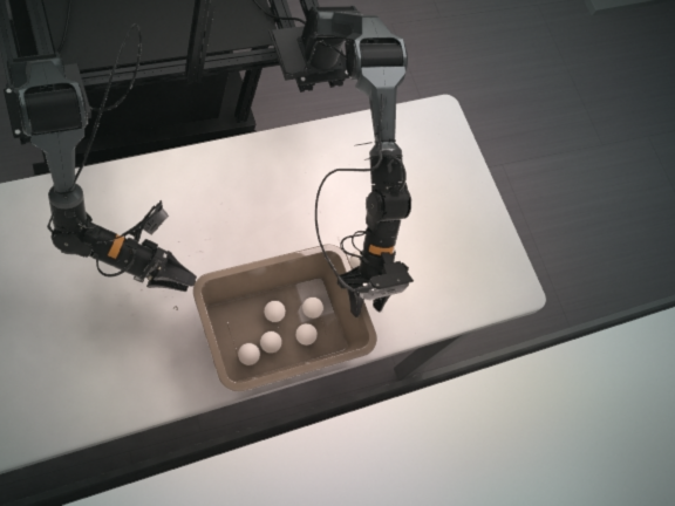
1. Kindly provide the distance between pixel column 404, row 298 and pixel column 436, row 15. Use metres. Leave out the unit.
1.61
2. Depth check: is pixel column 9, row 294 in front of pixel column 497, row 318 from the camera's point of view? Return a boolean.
true
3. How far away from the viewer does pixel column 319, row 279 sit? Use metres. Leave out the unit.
1.68
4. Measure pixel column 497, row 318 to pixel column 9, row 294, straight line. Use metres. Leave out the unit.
0.97
